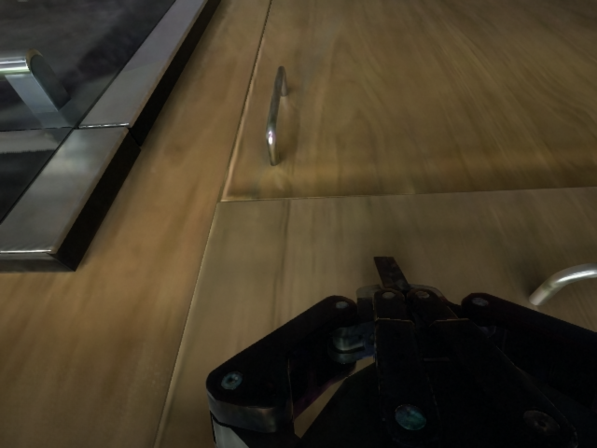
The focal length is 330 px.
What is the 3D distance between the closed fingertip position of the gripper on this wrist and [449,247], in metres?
0.05

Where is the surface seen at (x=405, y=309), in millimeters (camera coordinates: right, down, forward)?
(36, 29, 112)

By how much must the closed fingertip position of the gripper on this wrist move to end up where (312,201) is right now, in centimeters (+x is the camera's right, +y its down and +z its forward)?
(-3.4, -4.1, 4.9)

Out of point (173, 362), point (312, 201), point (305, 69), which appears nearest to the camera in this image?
point (173, 362)

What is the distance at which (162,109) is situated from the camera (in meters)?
0.33

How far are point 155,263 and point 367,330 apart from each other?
14.8 centimetres

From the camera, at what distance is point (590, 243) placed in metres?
0.18

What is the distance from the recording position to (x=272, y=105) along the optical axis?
0.25 metres

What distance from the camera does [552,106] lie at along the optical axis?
0.27m

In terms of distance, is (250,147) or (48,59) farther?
(48,59)

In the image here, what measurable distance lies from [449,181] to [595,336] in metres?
0.15

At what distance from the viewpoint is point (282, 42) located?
1.300 feet

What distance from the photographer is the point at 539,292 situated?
0.15 m

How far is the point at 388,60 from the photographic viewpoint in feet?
1.13

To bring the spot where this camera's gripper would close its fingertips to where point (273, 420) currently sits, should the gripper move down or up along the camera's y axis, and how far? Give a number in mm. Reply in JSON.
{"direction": "down", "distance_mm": 21}

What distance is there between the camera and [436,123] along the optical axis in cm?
26.8

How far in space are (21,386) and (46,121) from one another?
0.22 meters

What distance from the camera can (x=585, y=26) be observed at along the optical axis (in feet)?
1.17

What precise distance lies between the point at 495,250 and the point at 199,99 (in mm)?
297

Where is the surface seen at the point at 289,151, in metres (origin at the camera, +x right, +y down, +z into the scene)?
(-0.007, -0.058, 0.261)

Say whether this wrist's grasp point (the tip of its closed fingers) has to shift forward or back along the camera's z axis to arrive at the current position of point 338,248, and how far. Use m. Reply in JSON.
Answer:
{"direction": "forward", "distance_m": 0.023}

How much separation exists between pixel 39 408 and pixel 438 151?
0.940 feet

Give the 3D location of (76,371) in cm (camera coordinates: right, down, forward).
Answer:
(-11.5, 7.6, 16.9)

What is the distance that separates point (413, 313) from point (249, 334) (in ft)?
0.28

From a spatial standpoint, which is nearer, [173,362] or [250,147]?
[173,362]

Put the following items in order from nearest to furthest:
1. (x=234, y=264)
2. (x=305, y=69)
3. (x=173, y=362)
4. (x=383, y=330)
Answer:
(x=383, y=330) < (x=173, y=362) < (x=234, y=264) < (x=305, y=69)

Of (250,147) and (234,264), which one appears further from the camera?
(250,147)
